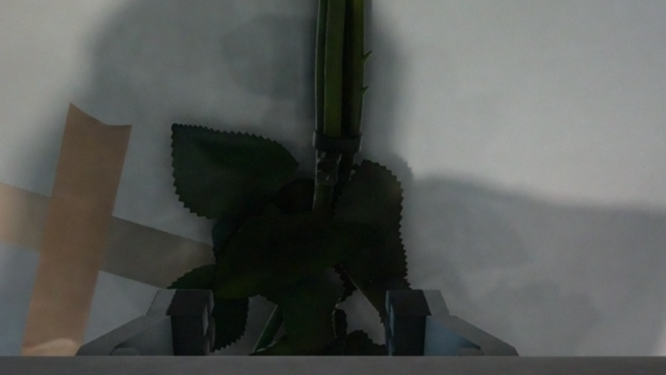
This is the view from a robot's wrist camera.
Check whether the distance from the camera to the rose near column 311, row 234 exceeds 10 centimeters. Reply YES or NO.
YES.

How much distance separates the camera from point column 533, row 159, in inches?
Approximately 9.8 inches.

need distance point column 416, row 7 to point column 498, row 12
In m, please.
Approximately 0.029 meters.

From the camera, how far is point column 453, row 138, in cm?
Approximately 24.6 centimeters.

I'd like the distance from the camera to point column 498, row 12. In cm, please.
Approximately 23.1 centimeters.

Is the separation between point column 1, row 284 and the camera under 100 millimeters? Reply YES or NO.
NO.

